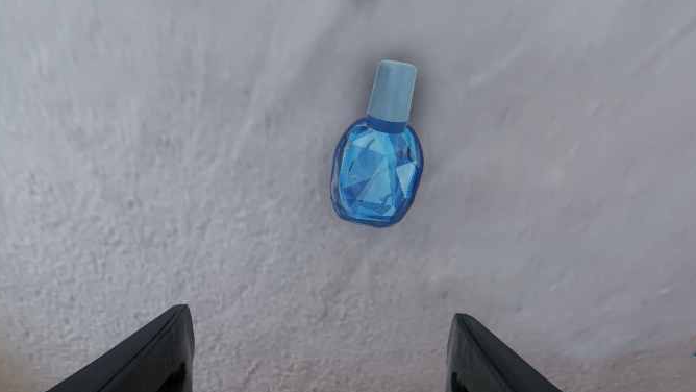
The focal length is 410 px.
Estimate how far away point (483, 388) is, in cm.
7.2
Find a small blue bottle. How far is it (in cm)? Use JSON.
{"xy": [383, 179], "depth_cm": 13.8}
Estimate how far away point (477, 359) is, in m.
0.075
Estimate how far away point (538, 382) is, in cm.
6.7
